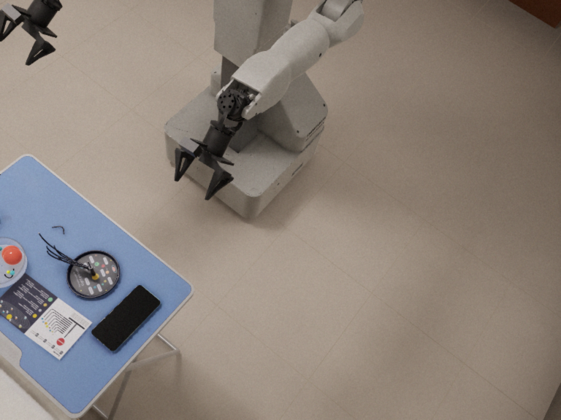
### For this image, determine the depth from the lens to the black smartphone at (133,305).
It's roughly 1.31m from the lens.

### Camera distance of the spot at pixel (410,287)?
Roughly 2.27m from the viewpoint.

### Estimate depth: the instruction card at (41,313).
1.27m from the camera.

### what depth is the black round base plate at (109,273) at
About 1.34m from the camera.

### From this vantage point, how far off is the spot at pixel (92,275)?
About 1.33m from the camera.

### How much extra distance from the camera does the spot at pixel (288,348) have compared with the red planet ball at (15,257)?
Around 0.79m deeper.

